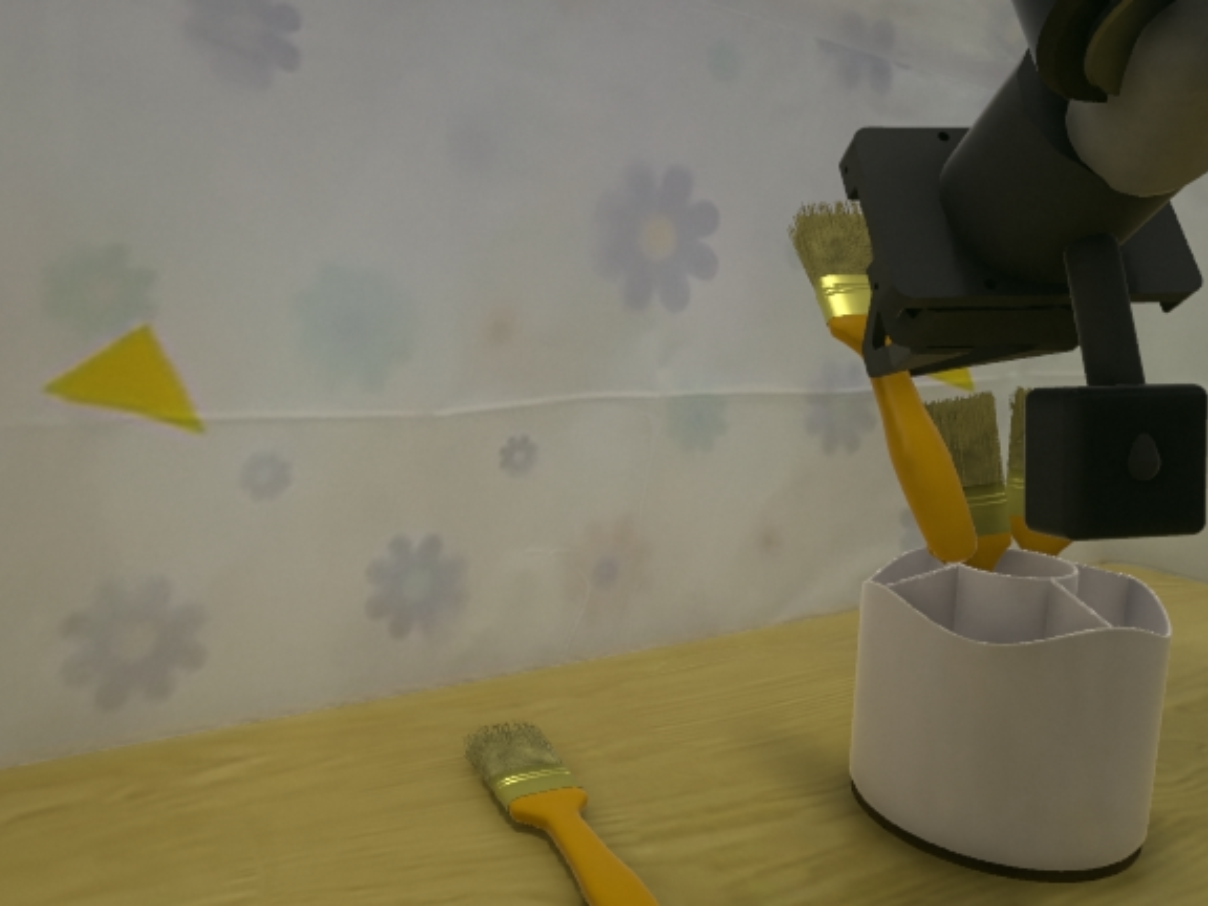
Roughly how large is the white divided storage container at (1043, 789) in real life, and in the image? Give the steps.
Actual size ≈ 14.3 cm
Edges: (984, 872), (1025, 549)
Apparent size = √((1025 - 984)² + (872 - 549)²) = 326 px
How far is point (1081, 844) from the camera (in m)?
0.378
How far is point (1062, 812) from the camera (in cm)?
37.6
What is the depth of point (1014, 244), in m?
0.281
